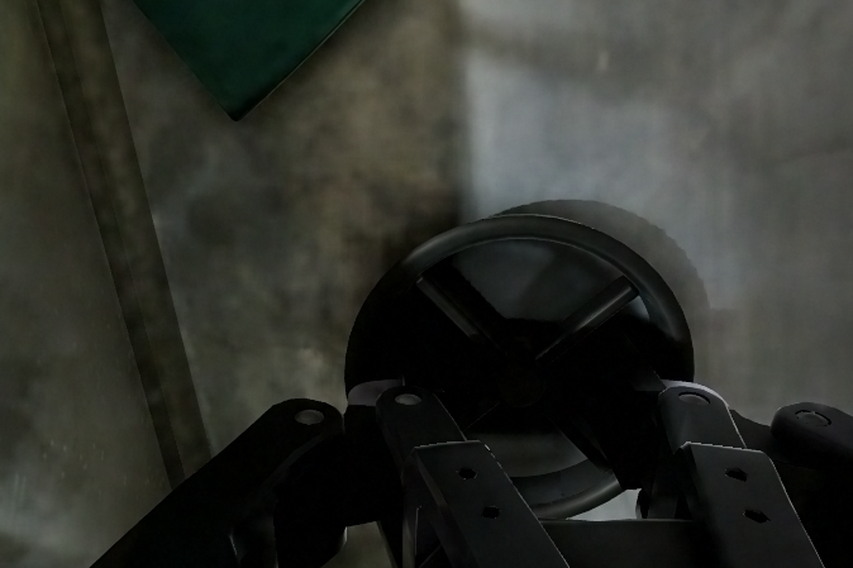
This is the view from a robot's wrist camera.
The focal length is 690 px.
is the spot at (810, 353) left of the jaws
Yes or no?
no
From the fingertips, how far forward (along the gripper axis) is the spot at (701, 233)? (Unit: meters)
0.015 m
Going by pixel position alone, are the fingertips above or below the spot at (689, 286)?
below
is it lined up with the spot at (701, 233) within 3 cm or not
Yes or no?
no
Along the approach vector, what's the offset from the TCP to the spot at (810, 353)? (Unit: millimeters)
13 mm
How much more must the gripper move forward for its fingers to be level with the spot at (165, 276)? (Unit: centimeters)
1.2 cm
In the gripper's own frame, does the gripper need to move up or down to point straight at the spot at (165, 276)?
up
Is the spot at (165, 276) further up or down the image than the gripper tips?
up
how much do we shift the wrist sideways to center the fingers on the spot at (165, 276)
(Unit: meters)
0.085 m to the left
